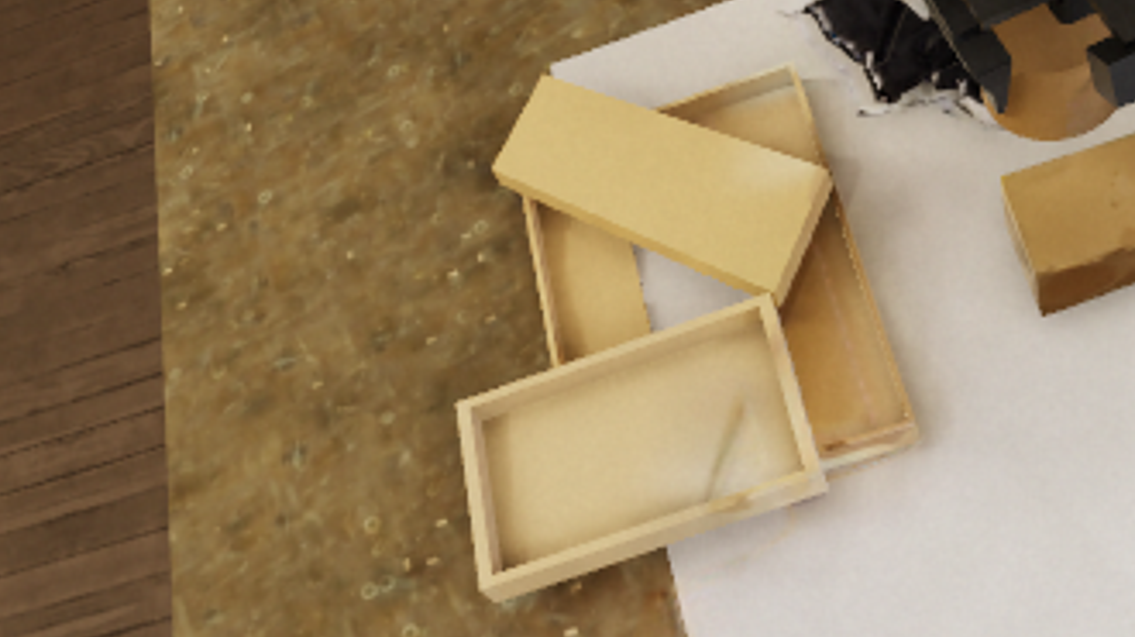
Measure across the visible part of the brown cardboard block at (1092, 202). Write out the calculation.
Physical span ≈ 8.2 cm
Endpoints: (1074, 152), (1124, 286)
Apparent span = √((1124 - 1074)² + (286 - 152)²) = 143 px
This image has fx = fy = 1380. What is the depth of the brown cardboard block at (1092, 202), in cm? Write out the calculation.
Distance from the camera = focal length × physical span / apparent span = 1380 × 8.2 / 143 = 79.1 cm
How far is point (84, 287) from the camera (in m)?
2.13
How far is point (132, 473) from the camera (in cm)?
192.4
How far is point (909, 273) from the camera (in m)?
0.84
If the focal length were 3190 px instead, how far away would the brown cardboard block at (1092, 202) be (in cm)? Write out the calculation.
Distance from the camera = focal length × physical span / apparent span = 3190 × 8.2 / 143 = 182.9 cm
